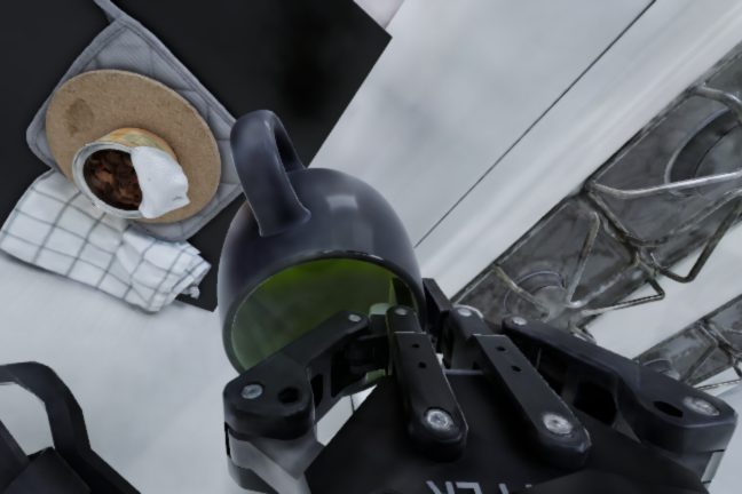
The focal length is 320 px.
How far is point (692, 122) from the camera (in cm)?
31.3
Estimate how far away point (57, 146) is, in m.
0.36
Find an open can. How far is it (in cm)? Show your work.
Location: (158, 164)
Endpoints: (110, 132), (146, 218)
Size in pixels = sqrt((146 - 110)^2 + (218 - 132)^2) = 93 px
True size: about 9.4 cm
Depth = focal length * true size / size in pixels = 320 * 9.4 / 93 = 32.3 cm
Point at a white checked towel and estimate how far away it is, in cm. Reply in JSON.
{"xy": [68, 241], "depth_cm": 43.4}
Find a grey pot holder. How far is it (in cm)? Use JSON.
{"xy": [116, 44], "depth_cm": 32.7}
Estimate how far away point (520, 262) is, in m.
0.40
